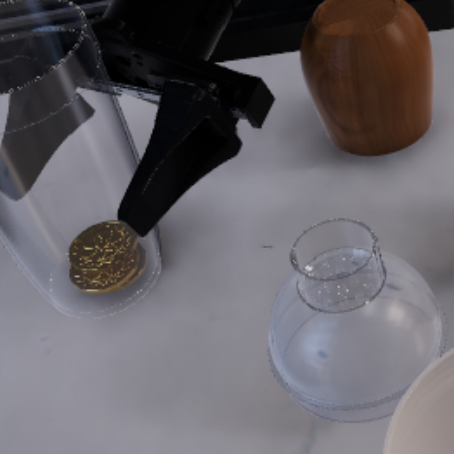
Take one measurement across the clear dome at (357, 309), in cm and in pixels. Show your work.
Physical size ≈ 8.0 cm
Edge pixels: (286, 391), (402, 260)
Size in the image = √((402 − 286)² + (391 − 260)²) = 175 px
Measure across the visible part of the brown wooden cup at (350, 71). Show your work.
Physical size ≈ 7.4 cm
Edge pixels: (301, 71), (433, 71)
Size in the image = 433 − 301 = 132 px
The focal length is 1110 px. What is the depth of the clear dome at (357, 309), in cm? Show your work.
Distance from the camera = focal length × physical size / size in the image = 1110 × 8.0 / 175 = 50.7 cm
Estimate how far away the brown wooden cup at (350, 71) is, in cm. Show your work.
Distance from the camera = focal length × physical size / size in the image = 1110 × 7.4 / 132 = 62.2 cm
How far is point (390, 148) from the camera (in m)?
0.643
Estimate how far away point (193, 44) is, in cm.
59.4
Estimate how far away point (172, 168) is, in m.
0.565
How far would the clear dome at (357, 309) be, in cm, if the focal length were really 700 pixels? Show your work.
Distance from the camera = focal length × physical size / size in the image = 700 × 8.0 / 175 = 32.0 cm
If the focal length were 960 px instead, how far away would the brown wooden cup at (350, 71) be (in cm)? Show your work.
Distance from the camera = focal length × physical size / size in the image = 960 × 7.4 / 132 = 53.8 cm
